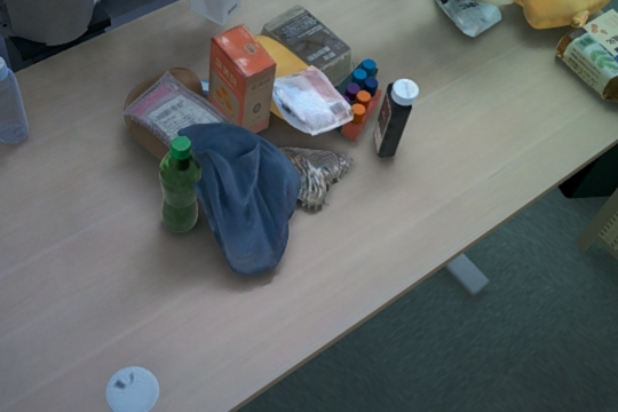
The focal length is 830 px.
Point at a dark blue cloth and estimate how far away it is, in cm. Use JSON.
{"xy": [263, 184], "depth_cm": 127.8}
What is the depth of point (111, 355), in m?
1.170
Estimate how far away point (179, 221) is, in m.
1.256
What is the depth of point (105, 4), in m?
1.701
